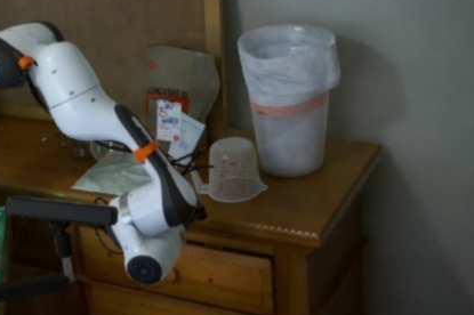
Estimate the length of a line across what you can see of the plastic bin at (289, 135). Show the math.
Physical size ≈ 16.9 cm
Edges: (255, 141), (325, 131)
Size in the image = √((325 - 255)² + (141 - 131)²) = 71 px
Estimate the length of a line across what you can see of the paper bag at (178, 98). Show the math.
Physical size ≈ 18.9 cm
Edges: (145, 98), (215, 100)
Size in the image = √((215 - 145)² + (100 - 98)²) = 70 px
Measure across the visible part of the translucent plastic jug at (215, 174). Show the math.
Physical size ≈ 15.9 cm
Edges: (194, 182), (256, 162)
Size in the image = √((256 - 194)² + (182 - 162)²) = 65 px
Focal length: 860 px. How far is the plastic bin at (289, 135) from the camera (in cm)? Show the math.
Distance = focal length × physical size / size in the image = 860 × 16.9 / 71 = 204.7 cm
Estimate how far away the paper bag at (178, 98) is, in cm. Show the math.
Distance = focal length × physical size / size in the image = 860 × 18.9 / 70 = 232.2 cm
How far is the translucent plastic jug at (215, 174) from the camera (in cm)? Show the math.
Distance = focal length × physical size / size in the image = 860 × 15.9 / 65 = 210.4 cm
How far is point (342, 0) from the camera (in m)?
2.148
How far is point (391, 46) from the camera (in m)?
2.131
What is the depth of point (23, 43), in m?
1.652
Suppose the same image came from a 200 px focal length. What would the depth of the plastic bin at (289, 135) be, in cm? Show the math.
Distance = focal length × physical size / size in the image = 200 × 16.9 / 71 = 47.6 cm
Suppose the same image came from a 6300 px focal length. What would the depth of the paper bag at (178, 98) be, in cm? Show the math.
Distance = focal length × physical size / size in the image = 6300 × 18.9 / 70 = 1701.0 cm
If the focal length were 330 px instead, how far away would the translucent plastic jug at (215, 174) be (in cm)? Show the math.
Distance = focal length × physical size / size in the image = 330 × 15.9 / 65 = 80.7 cm
